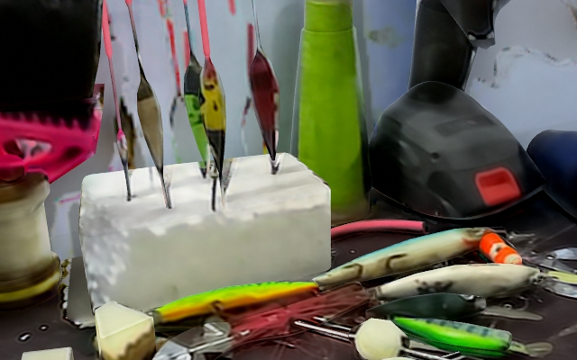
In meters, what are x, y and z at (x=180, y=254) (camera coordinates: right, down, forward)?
(-0.064, 0.044, 0.671)

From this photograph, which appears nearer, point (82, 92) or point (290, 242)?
point (82, 92)

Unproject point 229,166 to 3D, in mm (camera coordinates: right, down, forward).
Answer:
(-38, -9, 715)

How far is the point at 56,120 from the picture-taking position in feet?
2.16

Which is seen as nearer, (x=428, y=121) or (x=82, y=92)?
(x=82, y=92)

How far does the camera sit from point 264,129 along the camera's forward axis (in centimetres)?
69.1

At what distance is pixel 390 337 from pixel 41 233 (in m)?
0.23

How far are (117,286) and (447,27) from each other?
0.917 feet

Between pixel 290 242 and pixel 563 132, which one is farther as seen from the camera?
pixel 563 132

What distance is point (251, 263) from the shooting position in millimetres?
690

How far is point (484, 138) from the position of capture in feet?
2.46

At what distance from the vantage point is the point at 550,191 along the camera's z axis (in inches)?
30.57

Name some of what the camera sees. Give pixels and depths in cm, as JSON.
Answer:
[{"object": "float", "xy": [213, 99], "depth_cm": 64.5}, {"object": "small green lure", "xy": [481, 335], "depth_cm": 60.9}, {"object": "cordless drill", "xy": [417, 139], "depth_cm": 74.6}]

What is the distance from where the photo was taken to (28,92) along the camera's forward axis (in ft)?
2.10

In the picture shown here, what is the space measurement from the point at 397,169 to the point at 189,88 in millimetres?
169

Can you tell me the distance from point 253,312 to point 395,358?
0.330 ft

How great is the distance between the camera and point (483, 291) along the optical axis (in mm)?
660

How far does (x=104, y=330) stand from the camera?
59.5 cm
